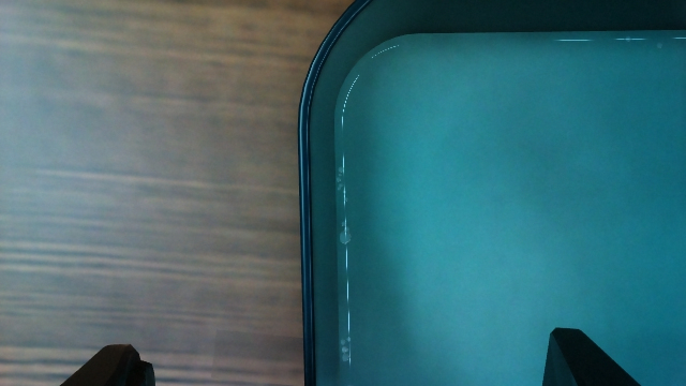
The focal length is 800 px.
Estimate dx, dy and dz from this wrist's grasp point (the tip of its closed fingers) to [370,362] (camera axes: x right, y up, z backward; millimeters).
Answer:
(4, -10, -57)

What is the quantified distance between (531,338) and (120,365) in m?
0.092

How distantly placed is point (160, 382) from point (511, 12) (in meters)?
0.096

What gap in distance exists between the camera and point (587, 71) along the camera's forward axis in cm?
14.9

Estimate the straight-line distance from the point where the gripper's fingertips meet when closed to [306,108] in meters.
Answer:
0.037

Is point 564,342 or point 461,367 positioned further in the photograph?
point 461,367

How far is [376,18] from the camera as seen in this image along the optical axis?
0.121 meters

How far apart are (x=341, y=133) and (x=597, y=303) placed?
0.060m

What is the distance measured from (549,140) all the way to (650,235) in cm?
2.8

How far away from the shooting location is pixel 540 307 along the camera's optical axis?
0.154 meters

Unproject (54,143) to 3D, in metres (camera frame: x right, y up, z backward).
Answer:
(-0.054, 0.009, -0.150)

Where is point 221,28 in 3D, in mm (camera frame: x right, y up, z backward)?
(-23, 31, -150)

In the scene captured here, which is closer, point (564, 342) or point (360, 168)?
point (564, 342)

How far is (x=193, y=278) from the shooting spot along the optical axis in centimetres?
15.7

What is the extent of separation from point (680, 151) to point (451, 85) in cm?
4.6

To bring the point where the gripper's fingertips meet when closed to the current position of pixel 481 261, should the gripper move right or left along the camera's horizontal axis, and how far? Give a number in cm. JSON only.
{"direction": "right", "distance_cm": 2.5}

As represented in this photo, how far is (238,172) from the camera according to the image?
155 millimetres

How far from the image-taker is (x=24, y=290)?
0.504 ft

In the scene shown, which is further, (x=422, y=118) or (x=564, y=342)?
(x=422, y=118)

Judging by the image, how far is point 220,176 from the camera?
15.4 cm

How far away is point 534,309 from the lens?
154 millimetres

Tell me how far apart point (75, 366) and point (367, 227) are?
0.063 m

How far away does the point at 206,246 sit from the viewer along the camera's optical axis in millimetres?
156

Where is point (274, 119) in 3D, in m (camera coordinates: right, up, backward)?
(-0.013, 0.014, -0.154)
